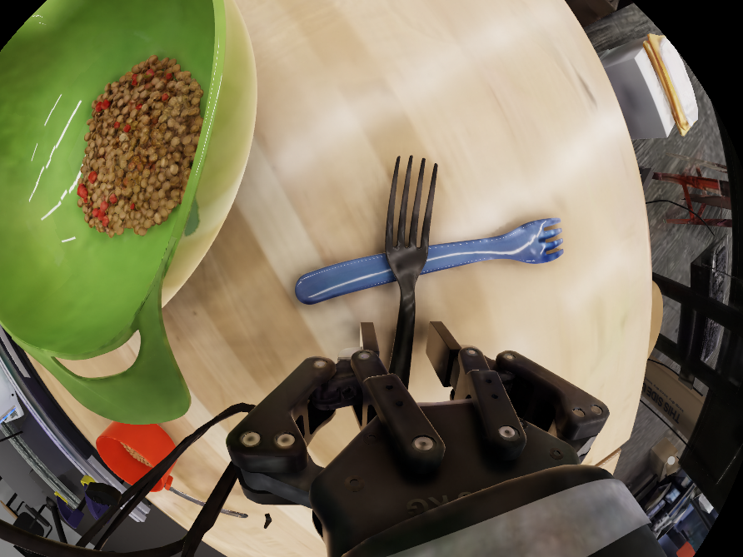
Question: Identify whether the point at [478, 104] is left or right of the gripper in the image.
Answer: right

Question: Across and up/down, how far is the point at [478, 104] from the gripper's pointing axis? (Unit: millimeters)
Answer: 44 millimeters to the right, 140 millimeters up

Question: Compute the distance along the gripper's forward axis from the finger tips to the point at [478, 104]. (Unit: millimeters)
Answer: around 5 millimeters

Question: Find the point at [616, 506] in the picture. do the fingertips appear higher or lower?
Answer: higher

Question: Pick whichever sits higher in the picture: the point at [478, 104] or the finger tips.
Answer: the point at [478, 104]

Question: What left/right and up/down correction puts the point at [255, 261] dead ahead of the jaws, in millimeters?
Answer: 83 millimeters to the left, 44 millimeters up

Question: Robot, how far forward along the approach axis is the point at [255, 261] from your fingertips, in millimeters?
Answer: around 7 millimeters

